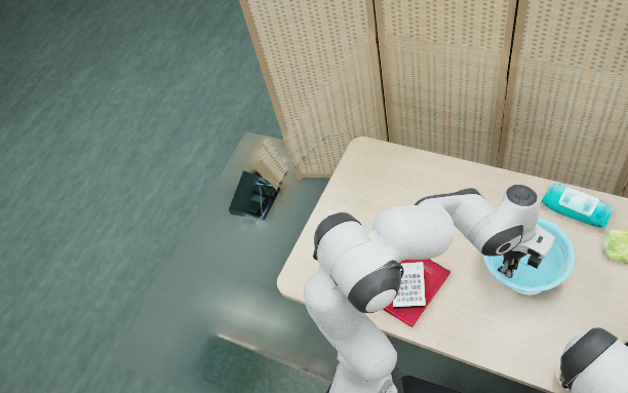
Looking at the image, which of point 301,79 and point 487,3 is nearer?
point 487,3

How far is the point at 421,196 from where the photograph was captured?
2.037 m

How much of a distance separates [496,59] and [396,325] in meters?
1.014

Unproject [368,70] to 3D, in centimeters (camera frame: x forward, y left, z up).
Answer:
(237.8, -22.1, 50.7)

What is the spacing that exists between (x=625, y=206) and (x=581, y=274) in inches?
11.56

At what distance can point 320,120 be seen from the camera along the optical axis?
8.772 ft

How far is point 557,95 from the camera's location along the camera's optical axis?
210.9 cm

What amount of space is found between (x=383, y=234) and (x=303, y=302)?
2.669 feet

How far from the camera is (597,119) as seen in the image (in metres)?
2.113

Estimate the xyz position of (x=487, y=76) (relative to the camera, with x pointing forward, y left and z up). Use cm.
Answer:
(217.7, -64.1, 44.2)

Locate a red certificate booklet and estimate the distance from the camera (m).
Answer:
(432, 285), 1.825 m

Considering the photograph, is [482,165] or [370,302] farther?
[482,165]

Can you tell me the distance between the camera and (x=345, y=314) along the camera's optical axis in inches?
47.71

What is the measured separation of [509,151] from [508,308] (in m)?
0.905

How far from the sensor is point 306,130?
274.9cm

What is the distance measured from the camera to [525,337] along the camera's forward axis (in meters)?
1.696

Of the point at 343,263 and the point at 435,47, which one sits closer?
the point at 343,263

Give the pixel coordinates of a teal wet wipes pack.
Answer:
(572, 199)

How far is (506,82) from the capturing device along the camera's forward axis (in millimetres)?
2161
